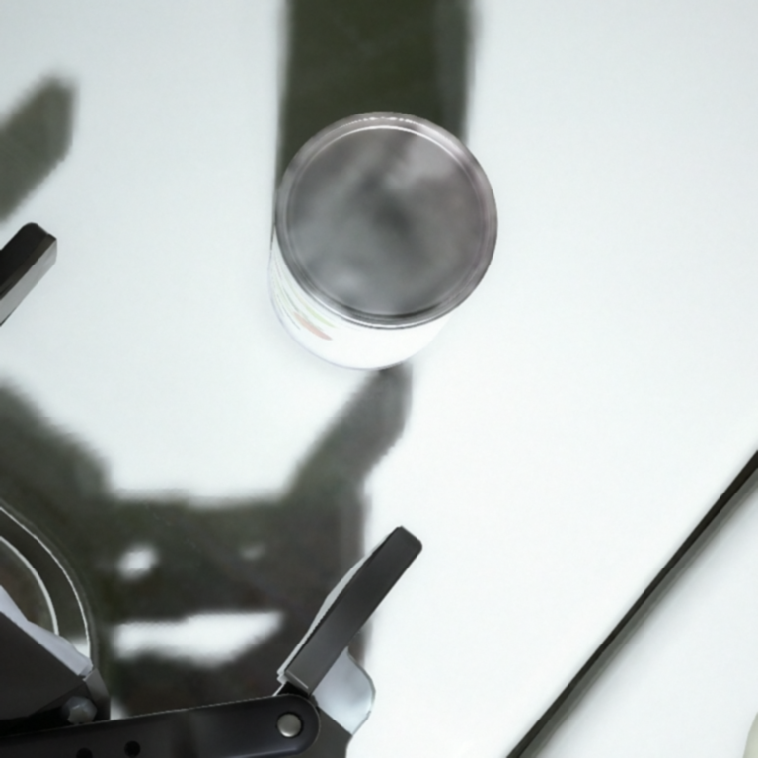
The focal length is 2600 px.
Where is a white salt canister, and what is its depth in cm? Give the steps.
Position in the image: (376, 202)
Edges: (288, 166), (456, 308)
Apparent size = sqrt((456 - 288)^2 + (308 - 166)^2) = 220 px
Real size: about 4.1 cm
Distance from the camera = focal length * real size / apparent size = 2600 * 4.1 / 220 = 48.5 cm
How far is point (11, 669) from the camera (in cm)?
48.6
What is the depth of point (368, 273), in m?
0.48
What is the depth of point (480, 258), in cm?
48.5
